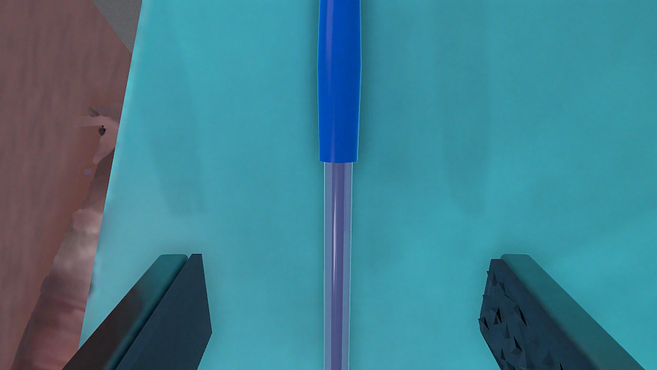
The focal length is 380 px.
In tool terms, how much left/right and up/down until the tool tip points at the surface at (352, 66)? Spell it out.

Right by zero inches, up by two inches

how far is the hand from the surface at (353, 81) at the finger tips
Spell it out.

Two inches

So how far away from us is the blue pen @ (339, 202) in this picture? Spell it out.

Three inches

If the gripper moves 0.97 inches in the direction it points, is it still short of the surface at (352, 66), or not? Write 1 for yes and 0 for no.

0

